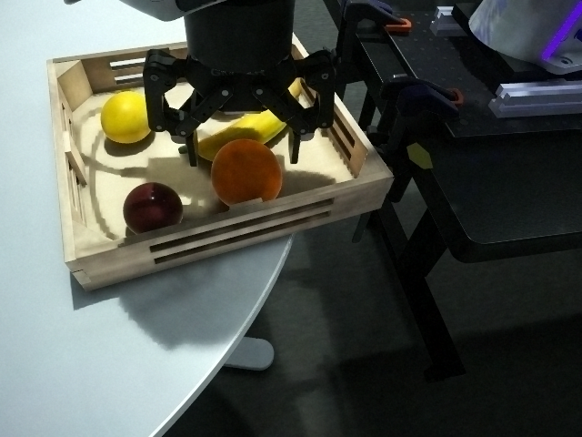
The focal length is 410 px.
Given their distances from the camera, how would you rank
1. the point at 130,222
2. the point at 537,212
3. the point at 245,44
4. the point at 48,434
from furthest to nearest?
the point at 537,212
the point at 130,222
the point at 48,434
the point at 245,44

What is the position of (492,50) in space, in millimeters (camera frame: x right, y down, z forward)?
(266, -222, 537)

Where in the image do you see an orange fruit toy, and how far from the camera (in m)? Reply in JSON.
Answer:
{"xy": [244, 158], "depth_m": 0.371}

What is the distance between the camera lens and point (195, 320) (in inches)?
13.85

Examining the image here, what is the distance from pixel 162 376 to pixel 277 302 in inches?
33.71

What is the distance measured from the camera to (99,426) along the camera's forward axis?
0.981ft

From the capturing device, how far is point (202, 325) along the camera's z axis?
35.0 cm

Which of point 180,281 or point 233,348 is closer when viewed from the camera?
point 233,348

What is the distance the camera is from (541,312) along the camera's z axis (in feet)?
3.98

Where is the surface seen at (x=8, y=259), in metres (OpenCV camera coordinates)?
(-0.259, 0.037, 0.373)

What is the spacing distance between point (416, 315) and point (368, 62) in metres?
0.70

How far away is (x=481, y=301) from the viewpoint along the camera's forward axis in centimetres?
122.0

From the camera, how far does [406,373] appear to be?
1.08m

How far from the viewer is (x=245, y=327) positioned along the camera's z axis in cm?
35.7

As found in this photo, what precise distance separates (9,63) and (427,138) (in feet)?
1.82

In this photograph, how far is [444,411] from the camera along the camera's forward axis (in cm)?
102.9

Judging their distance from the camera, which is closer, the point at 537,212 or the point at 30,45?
the point at 537,212

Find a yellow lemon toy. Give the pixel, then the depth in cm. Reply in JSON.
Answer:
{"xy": [130, 106], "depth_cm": 42.9}

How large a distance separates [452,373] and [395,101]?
727 mm
